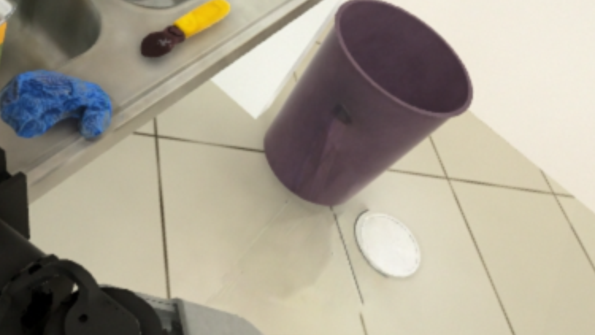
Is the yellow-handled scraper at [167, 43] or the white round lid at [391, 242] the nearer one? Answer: The yellow-handled scraper
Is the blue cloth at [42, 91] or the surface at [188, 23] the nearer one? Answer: The blue cloth at [42, 91]
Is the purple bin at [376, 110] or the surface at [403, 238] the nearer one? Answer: The purple bin at [376, 110]
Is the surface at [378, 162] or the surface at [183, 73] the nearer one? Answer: The surface at [183, 73]
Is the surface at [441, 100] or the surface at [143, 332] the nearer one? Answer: The surface at [143, 332]
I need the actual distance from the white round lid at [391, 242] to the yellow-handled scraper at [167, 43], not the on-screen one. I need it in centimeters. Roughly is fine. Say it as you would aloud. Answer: One hundred thirty-five centimetres
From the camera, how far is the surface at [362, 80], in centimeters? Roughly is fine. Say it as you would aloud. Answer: One hundred fifty centimetres
